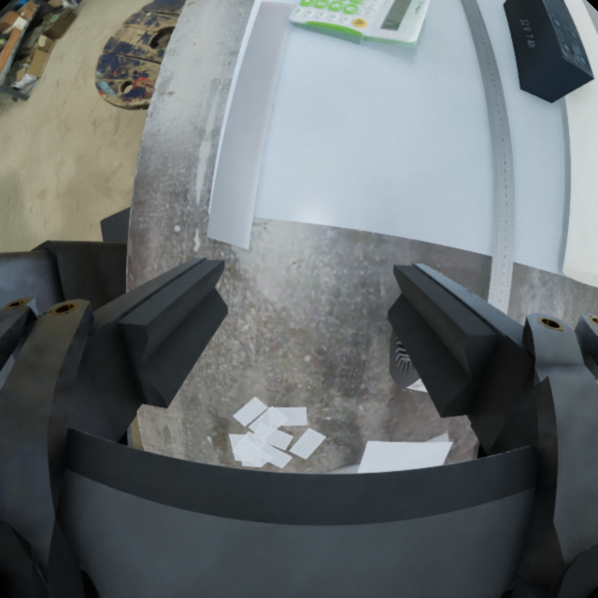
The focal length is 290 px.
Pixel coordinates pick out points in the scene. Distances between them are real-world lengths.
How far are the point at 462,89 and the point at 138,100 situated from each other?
63.1 cm

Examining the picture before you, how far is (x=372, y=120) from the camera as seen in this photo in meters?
0.249

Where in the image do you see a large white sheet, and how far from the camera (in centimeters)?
(344, 166), 25.8 centimeters

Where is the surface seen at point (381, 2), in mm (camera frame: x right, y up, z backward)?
(99, 355, -198)

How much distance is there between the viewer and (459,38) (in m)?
0.220

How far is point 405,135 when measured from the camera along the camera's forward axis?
0.818 feet

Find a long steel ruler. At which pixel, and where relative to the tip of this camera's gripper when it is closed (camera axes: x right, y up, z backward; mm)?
(505, 148), offset (235, 169, -129)

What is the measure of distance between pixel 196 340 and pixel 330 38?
35.6 centimetres

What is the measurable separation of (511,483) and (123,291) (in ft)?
1.293

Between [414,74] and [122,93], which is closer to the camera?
[414,74]

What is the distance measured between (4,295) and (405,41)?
447mm

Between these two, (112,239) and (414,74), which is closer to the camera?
(414,74)

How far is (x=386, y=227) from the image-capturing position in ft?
0.870

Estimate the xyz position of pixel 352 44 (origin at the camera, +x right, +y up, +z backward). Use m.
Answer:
(0.062, 0.293, -0.233)

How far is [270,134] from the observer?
10.08 inches

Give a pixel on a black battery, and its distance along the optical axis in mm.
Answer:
(536, 81), 194 mm

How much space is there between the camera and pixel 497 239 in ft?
0.840

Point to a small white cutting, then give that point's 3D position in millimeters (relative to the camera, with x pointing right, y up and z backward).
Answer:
(272, 420), at (-30, -136, -298)

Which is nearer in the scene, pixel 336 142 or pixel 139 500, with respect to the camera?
pixel 139 500

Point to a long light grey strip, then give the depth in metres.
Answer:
(257,94), 0.246 metres

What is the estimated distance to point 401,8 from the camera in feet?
0.627

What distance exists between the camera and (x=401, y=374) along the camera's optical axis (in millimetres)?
228
